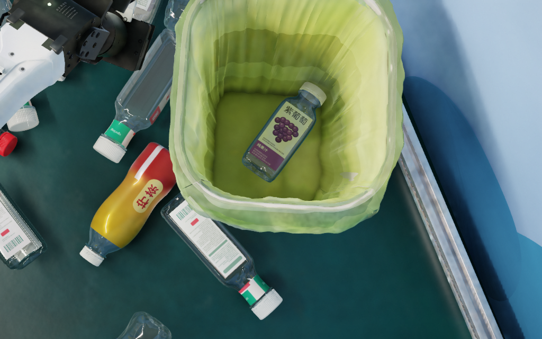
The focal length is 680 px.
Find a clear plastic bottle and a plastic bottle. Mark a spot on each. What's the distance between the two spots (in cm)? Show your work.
Clear plastic bottle: pixel (204, 242), depth ≈ 91.1 cm
Plastic bottle: pixel (288, 137), depth ≈ 93.3 cm
Difference across the image ≈ 18.3 cm
Depth difference = 93.3 − 91.1 = 2.2 cm
Total distance = √(difference across the image² + depth difference²) = √(18.3² + 2.2²) = 18.4 cm
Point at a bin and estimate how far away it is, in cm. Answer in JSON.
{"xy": [253, 203], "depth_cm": 68.2}
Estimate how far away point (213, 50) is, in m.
0.836
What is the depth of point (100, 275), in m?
0.947
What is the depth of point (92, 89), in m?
0.991
